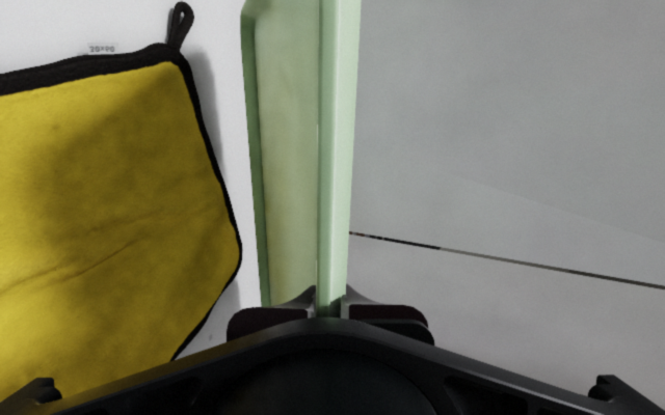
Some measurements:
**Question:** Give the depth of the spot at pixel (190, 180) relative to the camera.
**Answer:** 31.2cm

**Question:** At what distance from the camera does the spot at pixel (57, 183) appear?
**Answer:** 20.5cm

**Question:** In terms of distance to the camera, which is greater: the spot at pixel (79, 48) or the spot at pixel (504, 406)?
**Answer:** the spot at pixel (79, 48)

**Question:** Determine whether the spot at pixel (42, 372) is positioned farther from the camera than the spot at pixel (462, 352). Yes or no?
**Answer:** no

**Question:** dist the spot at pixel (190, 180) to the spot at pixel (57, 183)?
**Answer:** 11.4cm

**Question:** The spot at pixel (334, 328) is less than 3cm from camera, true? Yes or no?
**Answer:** no

